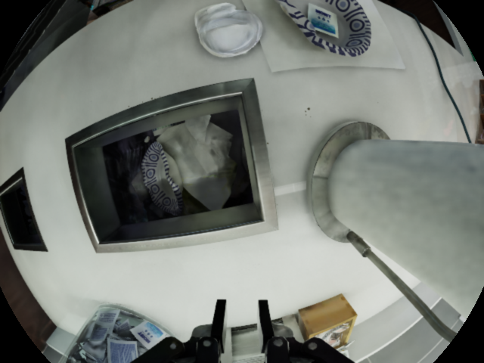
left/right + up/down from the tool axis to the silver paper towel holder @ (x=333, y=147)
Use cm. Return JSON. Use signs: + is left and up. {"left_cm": -10.6, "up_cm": 12.9}
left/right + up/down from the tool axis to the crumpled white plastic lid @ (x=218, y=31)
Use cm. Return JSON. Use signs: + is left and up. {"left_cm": 2.7, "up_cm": 26.4}
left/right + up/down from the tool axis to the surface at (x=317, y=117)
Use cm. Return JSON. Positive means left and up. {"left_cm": -9.2, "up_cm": 16.7}
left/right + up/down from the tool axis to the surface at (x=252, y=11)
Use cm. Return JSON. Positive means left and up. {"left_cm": -1.3, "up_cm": 31.7}
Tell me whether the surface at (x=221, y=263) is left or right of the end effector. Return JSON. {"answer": "left"}
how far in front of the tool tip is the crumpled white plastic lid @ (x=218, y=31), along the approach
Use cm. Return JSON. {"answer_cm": 6.6}
